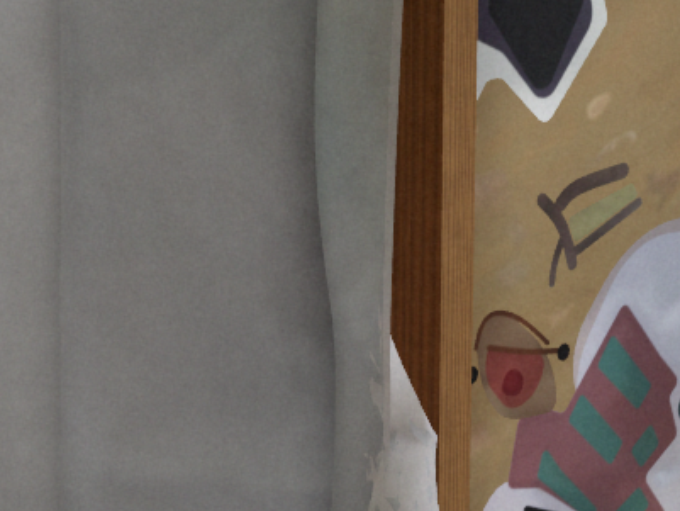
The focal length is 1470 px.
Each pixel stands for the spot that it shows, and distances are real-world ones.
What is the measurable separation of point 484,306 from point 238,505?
0.115 metres

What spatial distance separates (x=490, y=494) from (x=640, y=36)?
0.347 ft

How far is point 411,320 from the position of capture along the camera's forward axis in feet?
0.900

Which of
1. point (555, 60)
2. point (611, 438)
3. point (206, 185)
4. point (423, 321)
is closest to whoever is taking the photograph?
point (206, 185)

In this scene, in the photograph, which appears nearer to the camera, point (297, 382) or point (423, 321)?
point (297, 382)

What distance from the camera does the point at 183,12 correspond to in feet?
0.630

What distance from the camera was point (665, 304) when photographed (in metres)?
0.347

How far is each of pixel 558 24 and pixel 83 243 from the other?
142mm

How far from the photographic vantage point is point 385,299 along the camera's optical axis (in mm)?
175

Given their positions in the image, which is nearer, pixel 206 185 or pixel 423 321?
pixel 206 185

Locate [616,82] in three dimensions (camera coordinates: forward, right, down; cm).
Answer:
(32.3, 6.0, -3.8)

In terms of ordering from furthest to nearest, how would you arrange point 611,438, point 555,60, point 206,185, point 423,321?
1. point 611,438
2. point 555,60
3. point 423,321
4. point 206,185

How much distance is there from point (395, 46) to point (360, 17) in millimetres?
10

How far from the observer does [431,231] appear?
266mm

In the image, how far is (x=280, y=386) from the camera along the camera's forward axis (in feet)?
0.662

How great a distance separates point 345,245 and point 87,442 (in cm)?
4.9

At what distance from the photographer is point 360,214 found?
18.2cm

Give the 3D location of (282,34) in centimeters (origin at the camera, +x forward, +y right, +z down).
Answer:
(19.1, -0.7, -2.8)

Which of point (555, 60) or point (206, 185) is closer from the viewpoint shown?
point (206, 185)

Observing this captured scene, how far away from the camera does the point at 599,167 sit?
12.78 inches

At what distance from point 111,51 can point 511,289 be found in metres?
0.141

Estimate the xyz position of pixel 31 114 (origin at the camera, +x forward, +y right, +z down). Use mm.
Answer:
(196, -41, -19)

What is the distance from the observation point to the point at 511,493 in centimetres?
32.5
